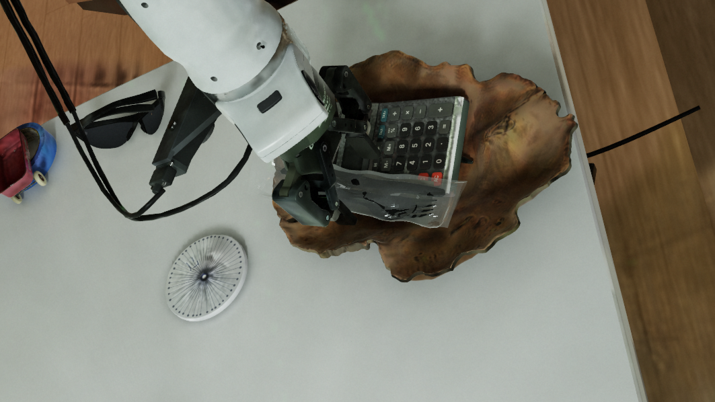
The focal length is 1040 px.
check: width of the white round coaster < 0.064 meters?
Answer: no
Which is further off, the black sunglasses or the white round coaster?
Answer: the black sunglasses
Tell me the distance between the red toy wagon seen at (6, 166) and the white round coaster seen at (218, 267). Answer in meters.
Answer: roughly 0.42 meters
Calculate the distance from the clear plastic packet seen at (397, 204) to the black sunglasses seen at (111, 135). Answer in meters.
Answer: roughly 0.48 meters
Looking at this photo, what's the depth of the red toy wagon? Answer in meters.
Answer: roughly 1.37 meters
